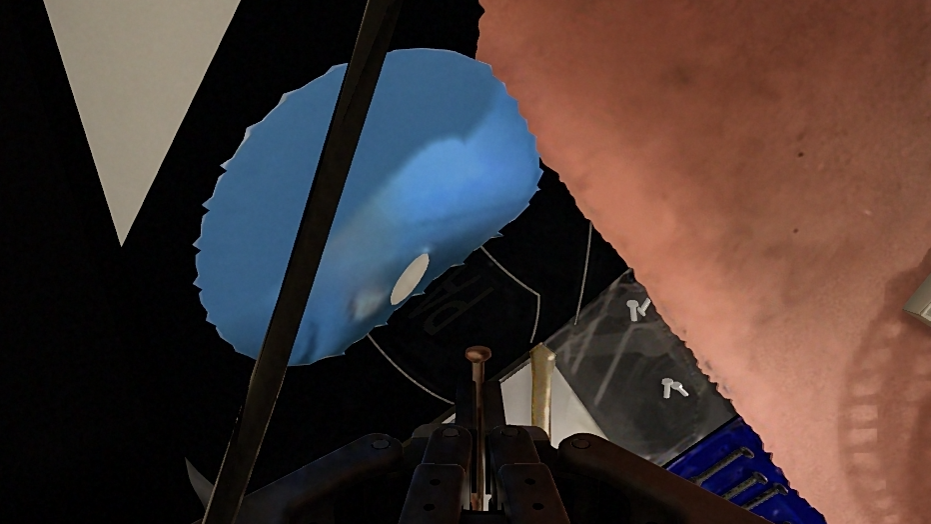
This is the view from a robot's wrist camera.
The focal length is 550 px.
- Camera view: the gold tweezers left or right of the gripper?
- right
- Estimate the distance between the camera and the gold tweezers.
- 206 mm
